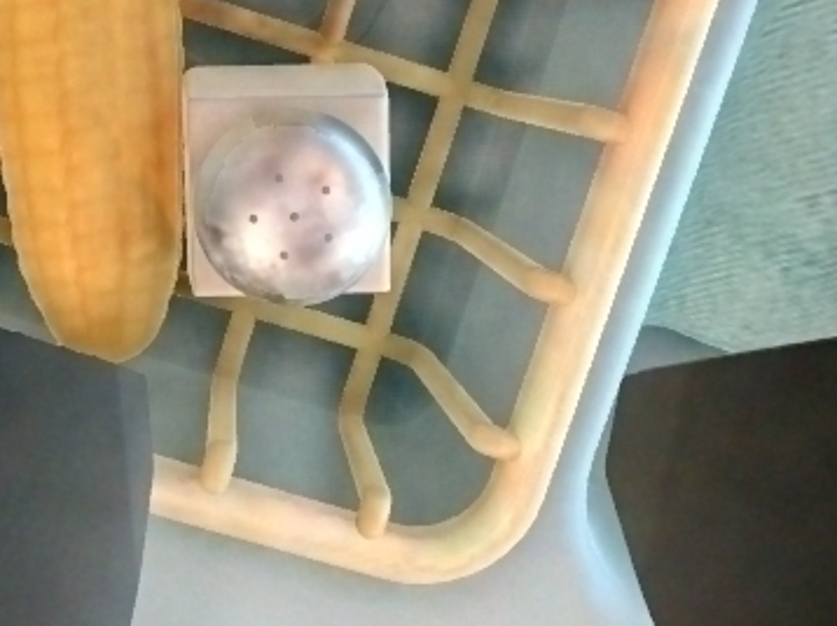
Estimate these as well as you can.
Check whether the yellow dish rack @ (x=522, y=473) sits less than 170 mm away from the jaw tips. (yes/no) yes
How far away from the fingertips is the white shaker @ (x=321, y=195)? 45 mm
How far is it, along the gripper's heading, from the fingertips to the point at (x=407, y=73)? 120 mm
Does the point at (x=407, y=73) lie on the left-hand or right-hand side of the gripper? right
